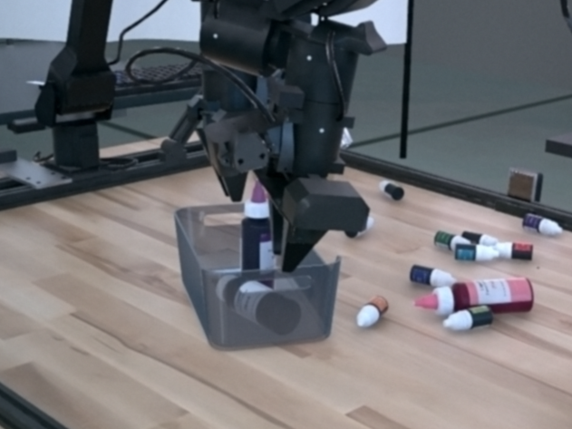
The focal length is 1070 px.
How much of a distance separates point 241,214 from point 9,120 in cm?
57.0

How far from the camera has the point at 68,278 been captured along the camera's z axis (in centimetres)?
113.0

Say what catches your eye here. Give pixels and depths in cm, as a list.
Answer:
- pink food coloring bottle [509,294]: 103.0 cm
- grey clear plastic bin [202,280]: 94.4 cm

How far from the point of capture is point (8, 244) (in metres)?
1.229

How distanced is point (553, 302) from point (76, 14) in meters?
0.670

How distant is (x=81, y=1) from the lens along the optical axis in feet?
4.269

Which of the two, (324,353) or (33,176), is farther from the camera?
(33,176)

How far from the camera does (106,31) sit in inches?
52.67

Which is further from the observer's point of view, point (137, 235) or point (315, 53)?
point (137, 235)

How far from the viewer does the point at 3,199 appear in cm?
134.1

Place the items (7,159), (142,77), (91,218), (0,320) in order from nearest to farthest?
(0,320) < (91,218) < (7,159) < (142,77)

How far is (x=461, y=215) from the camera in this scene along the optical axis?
135.1cm

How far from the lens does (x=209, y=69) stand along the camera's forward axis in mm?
1060

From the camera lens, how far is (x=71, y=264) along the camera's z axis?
46.08 inches

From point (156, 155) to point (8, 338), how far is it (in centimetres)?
60.1

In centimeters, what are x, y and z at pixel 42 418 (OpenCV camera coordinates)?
(-18.1, 15.2, 80.8)

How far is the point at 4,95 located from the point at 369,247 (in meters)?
0.882

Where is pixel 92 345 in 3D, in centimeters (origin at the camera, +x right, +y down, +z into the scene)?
(-17.4, 11.8, 97.6)
